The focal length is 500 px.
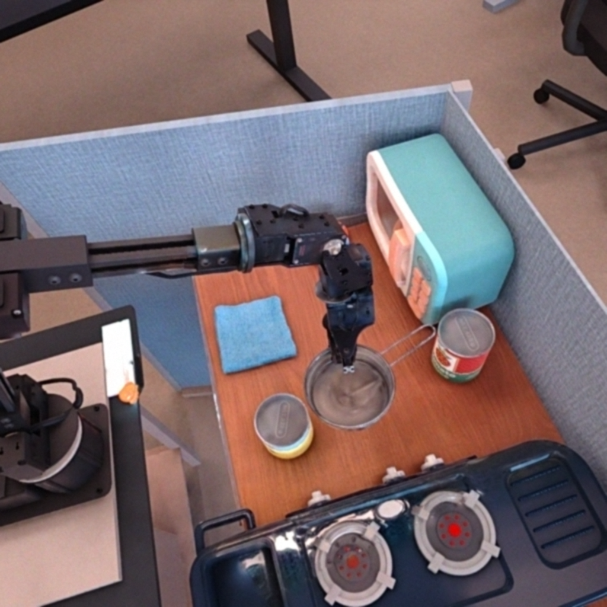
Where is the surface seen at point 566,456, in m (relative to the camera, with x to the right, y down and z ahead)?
(0.289, 0.167, 0.550)

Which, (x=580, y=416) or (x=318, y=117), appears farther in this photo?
(x=318, y=117)

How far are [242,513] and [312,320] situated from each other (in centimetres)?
27.8

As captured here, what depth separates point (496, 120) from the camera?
189.7 centimetres

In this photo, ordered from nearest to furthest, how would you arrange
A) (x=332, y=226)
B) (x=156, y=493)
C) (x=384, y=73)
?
(x=332, y=226) < (x=156, y=493) < (x=384, y=73)

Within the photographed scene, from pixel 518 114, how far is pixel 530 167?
0.914 ft

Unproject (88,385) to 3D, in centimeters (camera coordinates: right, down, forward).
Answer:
(-30.3, 11.6, 70.7)

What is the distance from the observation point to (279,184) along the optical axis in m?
0.776

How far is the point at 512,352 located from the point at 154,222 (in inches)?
23.16

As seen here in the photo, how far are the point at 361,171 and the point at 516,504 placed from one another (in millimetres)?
493

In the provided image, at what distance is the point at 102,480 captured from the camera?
0.611 meters

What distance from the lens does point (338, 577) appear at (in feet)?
1.693

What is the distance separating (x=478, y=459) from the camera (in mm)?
562

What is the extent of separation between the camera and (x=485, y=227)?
23.12 inches

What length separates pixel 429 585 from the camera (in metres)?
0.507

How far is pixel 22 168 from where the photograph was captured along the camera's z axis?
0.721 m
